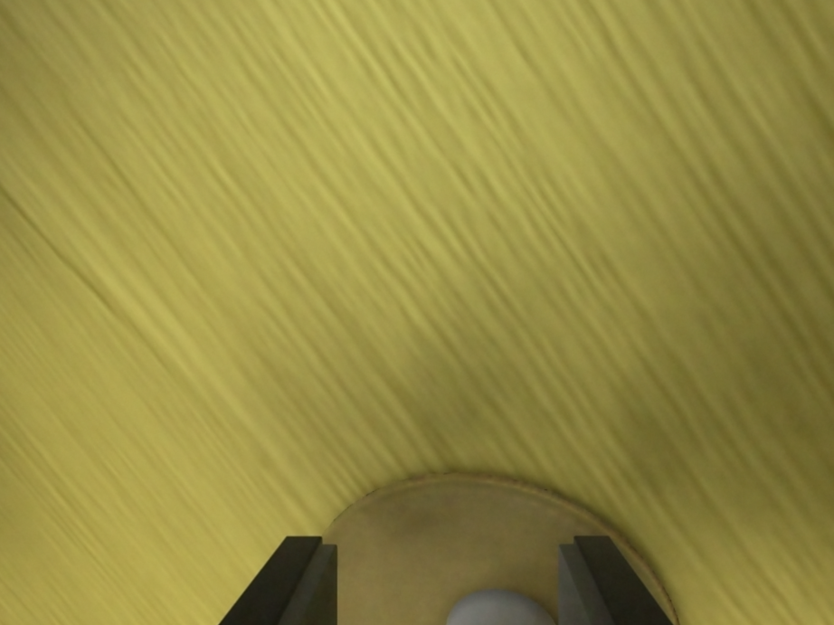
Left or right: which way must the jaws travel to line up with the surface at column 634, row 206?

right

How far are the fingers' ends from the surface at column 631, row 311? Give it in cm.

~6.9cm

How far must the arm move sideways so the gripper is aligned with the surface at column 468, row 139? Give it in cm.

0.4cm right

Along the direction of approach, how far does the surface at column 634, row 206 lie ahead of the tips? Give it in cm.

~1.3cm

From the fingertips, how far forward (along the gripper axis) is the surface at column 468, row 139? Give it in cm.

~1.6cm

